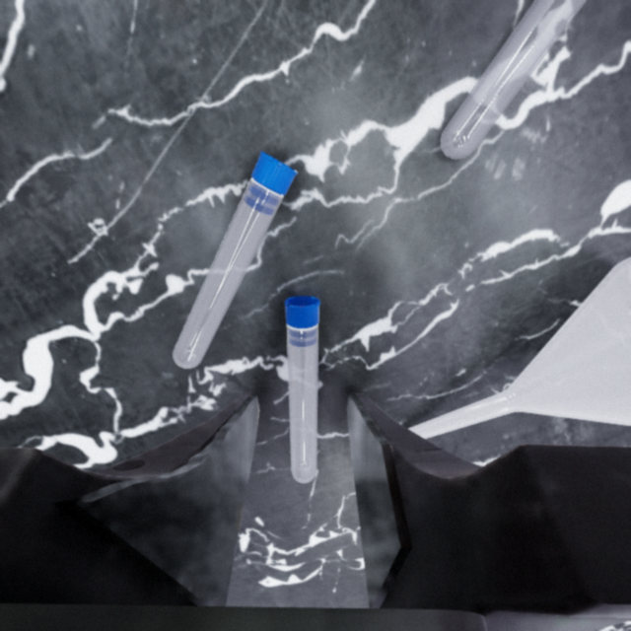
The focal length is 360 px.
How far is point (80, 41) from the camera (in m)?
0.110
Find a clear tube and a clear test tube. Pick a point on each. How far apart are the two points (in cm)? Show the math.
Clear tube: at (303, 365), depth: about 13.5 cm
Clear test tube: at (492, 89), depth: about 10.3 cm
Difference across the image: about 10.1 cm
Depth difference = 13.5 - 10.3 = 3.2 cm
Distance = sqrt(difference across the image^2 + depth difference^2) = sqrt(10.1^2 + 3.2^2) = 10.6 cm
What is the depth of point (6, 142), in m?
0.120
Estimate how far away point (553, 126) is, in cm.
11.7
